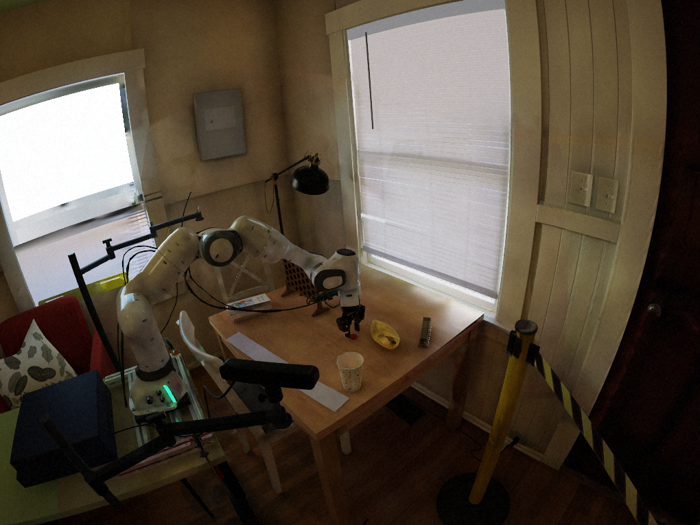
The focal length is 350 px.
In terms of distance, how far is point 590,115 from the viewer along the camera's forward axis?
892 mm

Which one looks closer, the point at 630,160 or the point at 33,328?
the point at 630,160

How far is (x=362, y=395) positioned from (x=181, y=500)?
1.196 meters

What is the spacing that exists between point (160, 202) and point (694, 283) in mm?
2585

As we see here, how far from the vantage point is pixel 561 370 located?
126.2 centimetres

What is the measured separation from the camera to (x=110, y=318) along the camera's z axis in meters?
1.816

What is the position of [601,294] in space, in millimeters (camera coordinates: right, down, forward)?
(904, 114, 1048)

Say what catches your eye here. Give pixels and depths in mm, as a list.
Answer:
- white chair (199, 351): 1076 mm
- white paper strip (246, 346): 1367 mm
- white paper cup (351, 379): 1078 mm

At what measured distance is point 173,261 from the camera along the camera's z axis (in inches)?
36.13

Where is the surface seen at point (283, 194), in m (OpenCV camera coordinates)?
(-0.470, -0.482, 2.451)

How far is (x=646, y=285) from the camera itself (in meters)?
0.904

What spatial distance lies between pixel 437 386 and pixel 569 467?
89.8 centimetres

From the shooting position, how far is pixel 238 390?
1483mm

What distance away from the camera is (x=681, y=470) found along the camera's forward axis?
2.734 ft

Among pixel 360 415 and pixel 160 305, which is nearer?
pixel 360 415

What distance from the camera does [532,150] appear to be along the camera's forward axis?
1087 mm

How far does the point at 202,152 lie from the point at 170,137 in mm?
224

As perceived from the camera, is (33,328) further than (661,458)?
Yes
